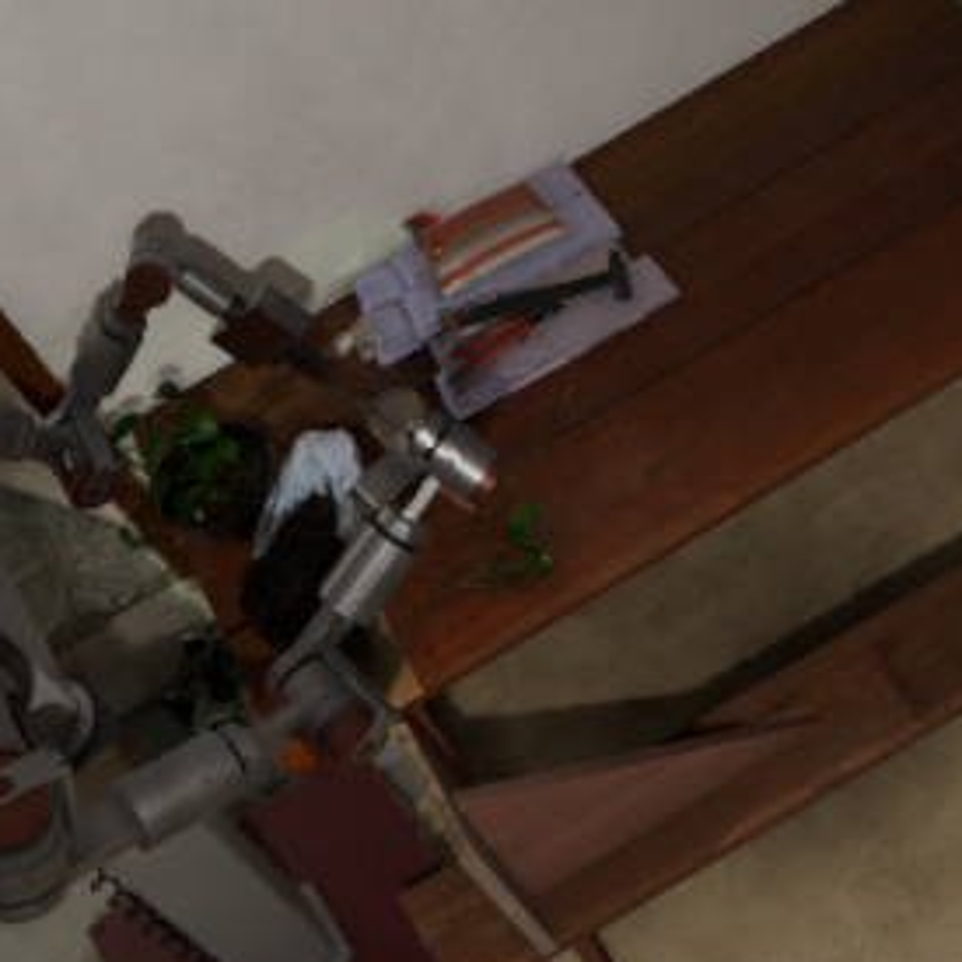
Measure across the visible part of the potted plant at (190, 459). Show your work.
Physical span ≈ 17.9 cm
Opposite edges: (167, 521), (208, 413)
Apparent span = √((208 - 167)² + (521 - 413)²) = 116 px
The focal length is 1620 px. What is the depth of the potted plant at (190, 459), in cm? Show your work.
Distance = focal length · physical span / apparent span = 1620 · 17.9 / 116 = 250.0 cm
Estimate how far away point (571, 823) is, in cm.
237.0
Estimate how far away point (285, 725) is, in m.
1.824
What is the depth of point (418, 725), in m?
2.455
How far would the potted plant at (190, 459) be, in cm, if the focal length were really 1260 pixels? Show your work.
Distance = focal length · physical span / apparent span = 1260 · 17.9 / 116 = 194.4 cm
